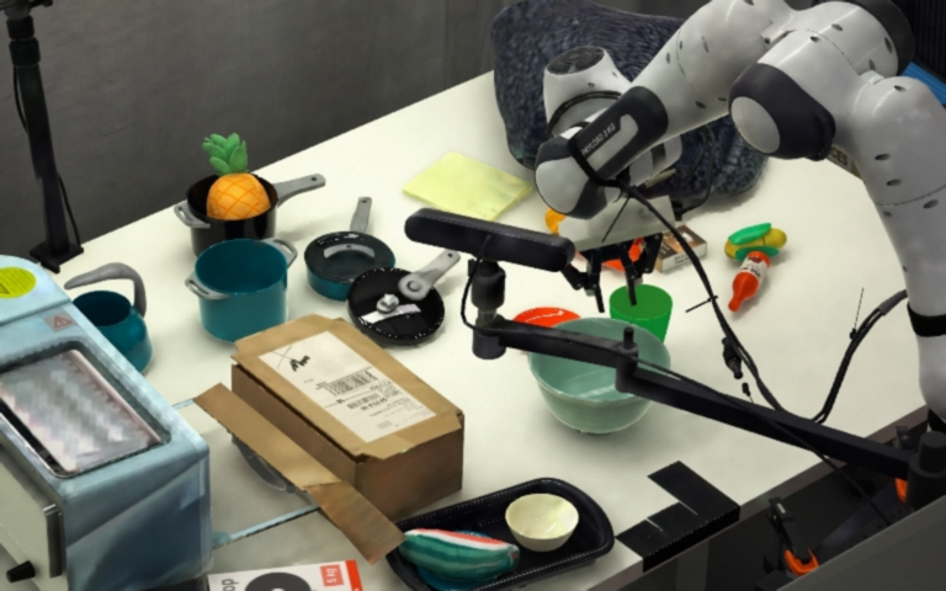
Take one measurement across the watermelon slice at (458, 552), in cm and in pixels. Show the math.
Actual size ~ 5.4 cm
Opposite edges: (454, 581), (461, 533)
Apparent size = sqrt((461 - 454)**2 + (581 - 533)**2) = 49 px
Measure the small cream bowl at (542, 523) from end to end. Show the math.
Actual size ~ 7.9 cm
Opposite edges: (507, 522), (577, 522)
Apparent size = 577 - 507 = 70 px
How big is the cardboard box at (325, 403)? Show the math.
Actual size ~ 29.3 cm
Opposite edges: (250, 334), (433, 503)
Apparent size = sqrt((433 - 250)**2 + (503 - 334)**2) = 249 px
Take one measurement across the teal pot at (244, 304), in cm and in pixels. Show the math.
Actual size ~ 12.0 cm
Opposite edges: (198, 304), (289, 268)
Apparent size = sqrt((289 - 198)**2 + (304 - 268)**2) = 98 px
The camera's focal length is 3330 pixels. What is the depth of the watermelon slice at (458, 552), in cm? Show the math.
Depth = focal length * actual size / apparent size = 3330 * 5.4 / 49 = 367.0 cm
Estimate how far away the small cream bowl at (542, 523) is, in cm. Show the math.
Depth = focal length * actual size / apparent size = 3330 * 7.9 / 70 = 375.8 cm
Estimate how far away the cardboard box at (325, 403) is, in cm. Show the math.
Depth = focal length * actual size / apparent size = 3330 * 29.3 / 249 = 391.8 cm
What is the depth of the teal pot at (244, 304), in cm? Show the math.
Depth = focal length * actual size / apparent size = 3330 * 12.0 / 98 = 407.8 cm
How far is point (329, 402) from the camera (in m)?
3.780
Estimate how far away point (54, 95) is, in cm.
444.0
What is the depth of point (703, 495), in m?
3.849
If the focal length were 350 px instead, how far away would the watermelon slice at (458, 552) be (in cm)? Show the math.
Depth = focal length * actual size / apparent size = 350 * 5.4 / 49 = 38.6 cm
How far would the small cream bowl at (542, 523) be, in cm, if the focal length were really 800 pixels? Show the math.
Depth = focal length * actual size / apparent size = 800 * 7.9 / 70 = 90.3 cm
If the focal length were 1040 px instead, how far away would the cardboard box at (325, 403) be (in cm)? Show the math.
Depth = focal length * actual size / apparent size = 1040 * 29.3 / 249 = 122.4 cm
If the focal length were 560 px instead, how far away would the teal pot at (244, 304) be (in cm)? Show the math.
Depth = focal length * actual size / apparent size = 560 * 12.0 / 98 = 68.6 cm
